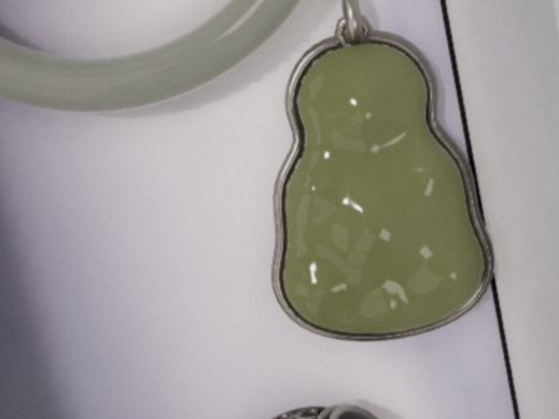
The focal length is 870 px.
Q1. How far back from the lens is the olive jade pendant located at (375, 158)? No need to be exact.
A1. About 12 cm from the camera.

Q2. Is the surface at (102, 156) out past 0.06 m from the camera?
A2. yes

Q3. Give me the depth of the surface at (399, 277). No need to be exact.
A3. Roughly 12 cm.

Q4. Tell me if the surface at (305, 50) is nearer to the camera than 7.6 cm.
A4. no

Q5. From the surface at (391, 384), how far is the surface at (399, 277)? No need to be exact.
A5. Just about 2 cm.

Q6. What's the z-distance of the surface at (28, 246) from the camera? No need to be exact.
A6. It's roughly 13 cm from the lens.

